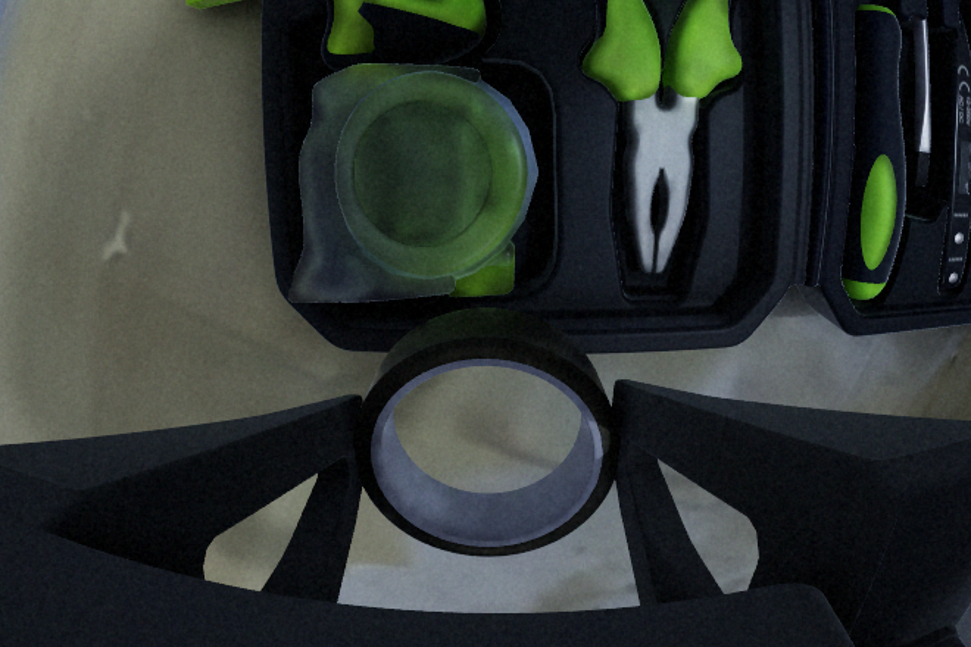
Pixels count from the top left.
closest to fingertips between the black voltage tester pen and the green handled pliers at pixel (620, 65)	the green handled pliers
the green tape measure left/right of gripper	left
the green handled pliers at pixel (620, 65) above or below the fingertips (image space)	above
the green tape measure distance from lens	0.13 metres
